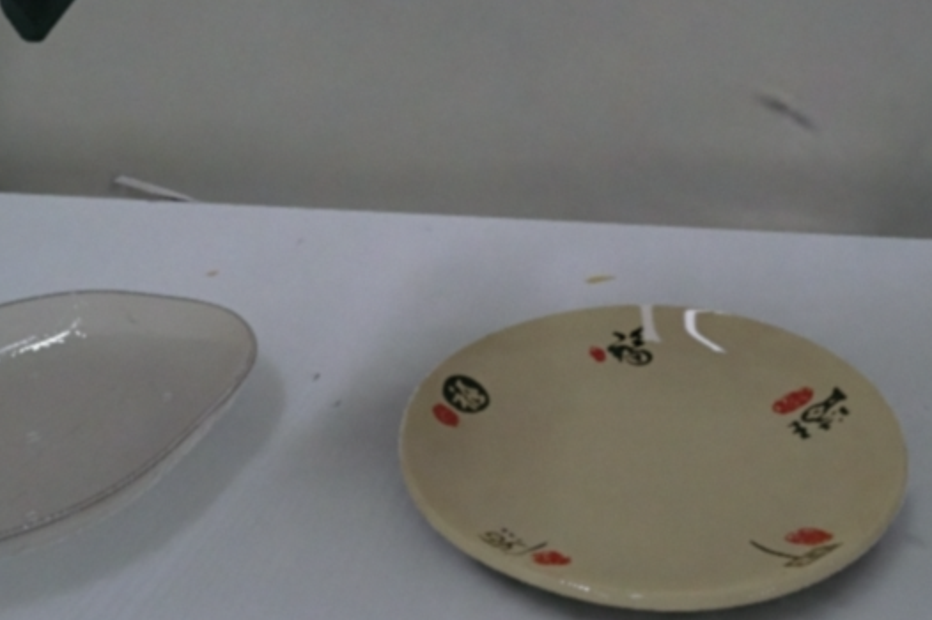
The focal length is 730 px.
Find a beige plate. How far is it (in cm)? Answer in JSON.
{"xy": [645, 404], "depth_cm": 26.5}
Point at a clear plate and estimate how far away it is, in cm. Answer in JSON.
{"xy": [77, 440], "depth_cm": 25.6}
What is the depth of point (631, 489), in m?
0.23
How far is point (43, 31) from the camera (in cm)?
16.9
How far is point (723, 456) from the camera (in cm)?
24.0
